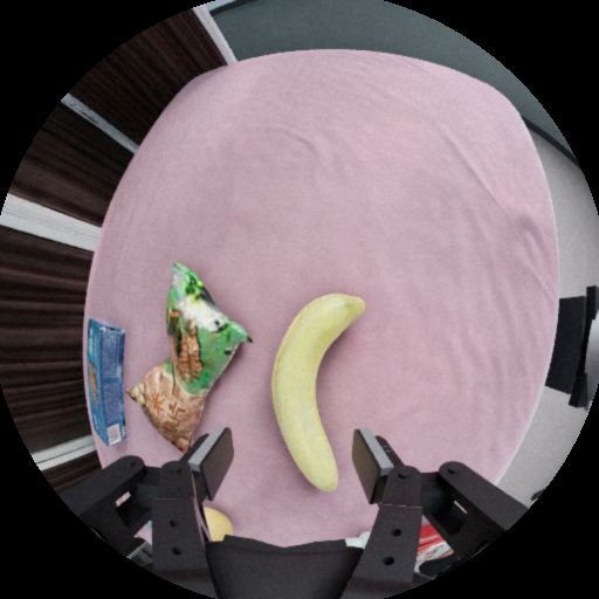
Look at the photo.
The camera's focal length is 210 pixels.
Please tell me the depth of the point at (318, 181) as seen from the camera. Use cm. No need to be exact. 19 centimetres
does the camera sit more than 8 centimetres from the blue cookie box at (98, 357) Yes
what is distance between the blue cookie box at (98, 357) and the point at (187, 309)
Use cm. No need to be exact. 18 centimetres
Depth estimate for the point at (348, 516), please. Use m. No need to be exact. 0.15 metres
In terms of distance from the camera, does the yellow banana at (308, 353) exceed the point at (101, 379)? No
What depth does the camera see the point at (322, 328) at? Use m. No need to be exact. 0.14 metres
